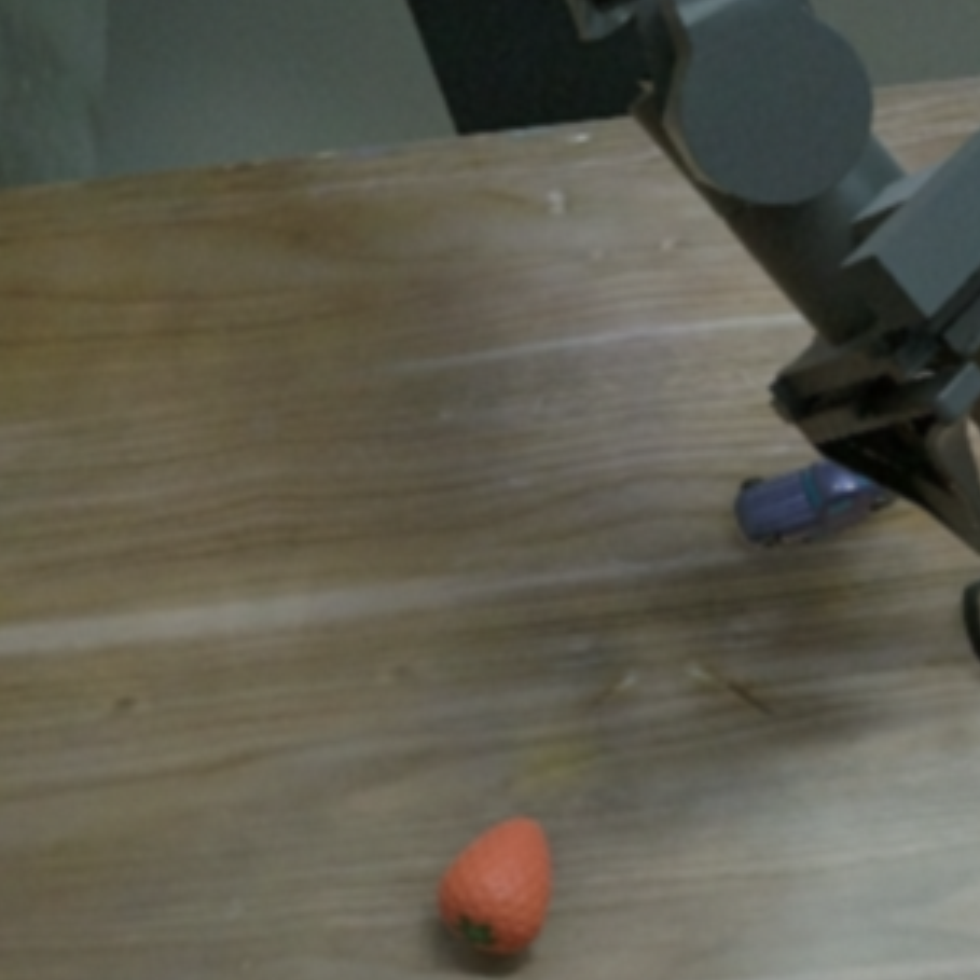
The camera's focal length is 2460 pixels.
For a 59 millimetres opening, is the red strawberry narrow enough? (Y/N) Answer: Y
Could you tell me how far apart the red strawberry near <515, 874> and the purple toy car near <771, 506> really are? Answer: 183 millimetres
